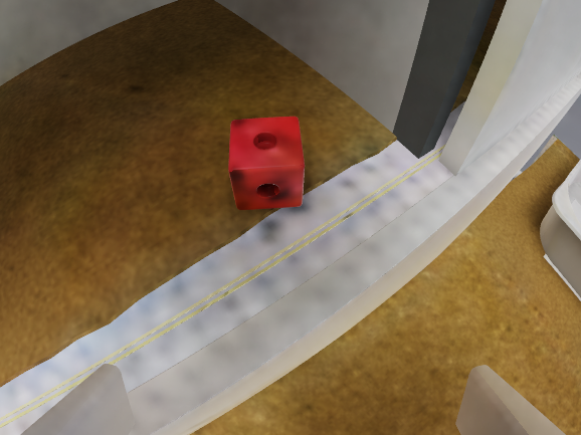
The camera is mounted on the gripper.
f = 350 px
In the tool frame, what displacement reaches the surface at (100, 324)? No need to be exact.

10 cm left / 2 cm down / 7 cm forward

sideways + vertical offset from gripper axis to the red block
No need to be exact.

1 cm left / 5 cm up

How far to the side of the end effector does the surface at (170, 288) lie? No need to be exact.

6 cm left

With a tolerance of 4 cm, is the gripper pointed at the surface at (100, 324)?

no

